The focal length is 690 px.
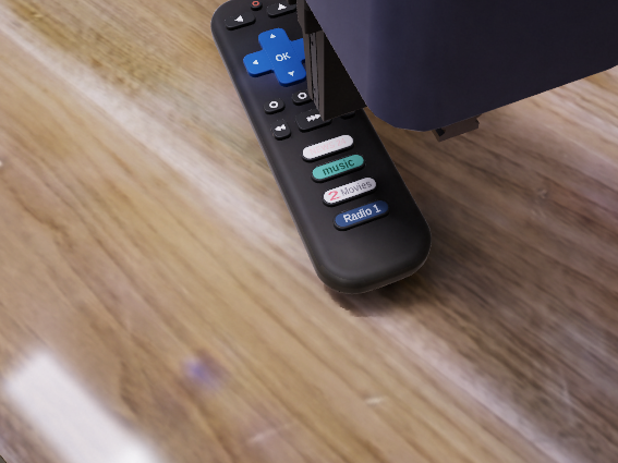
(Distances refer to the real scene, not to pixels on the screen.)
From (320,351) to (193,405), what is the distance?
1.72 inches

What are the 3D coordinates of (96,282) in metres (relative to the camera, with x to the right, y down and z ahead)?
(-0.074, 0.018, 0.242)

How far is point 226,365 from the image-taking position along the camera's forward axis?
0.735 ft

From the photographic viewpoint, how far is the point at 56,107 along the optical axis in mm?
285

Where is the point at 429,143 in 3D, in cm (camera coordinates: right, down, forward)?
(4.7, -3.4, 26.7)

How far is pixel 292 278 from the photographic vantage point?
240 mm

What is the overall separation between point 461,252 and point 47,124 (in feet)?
0.56

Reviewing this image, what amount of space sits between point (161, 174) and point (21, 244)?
0.06 metres

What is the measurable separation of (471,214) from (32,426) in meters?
0.16

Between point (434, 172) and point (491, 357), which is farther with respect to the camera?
point (434, 172)

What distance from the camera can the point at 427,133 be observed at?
270mm

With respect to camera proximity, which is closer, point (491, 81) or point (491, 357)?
point (491, 81)

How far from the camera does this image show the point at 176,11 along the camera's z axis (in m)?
0.31

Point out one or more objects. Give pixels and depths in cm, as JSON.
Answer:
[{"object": "black tv remote", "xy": [347, 240], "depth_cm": 22.3}]

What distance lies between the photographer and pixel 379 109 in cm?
10.3

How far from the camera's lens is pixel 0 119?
283mm

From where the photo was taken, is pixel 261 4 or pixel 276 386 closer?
pixel 276 386

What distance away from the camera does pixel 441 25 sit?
0.09m
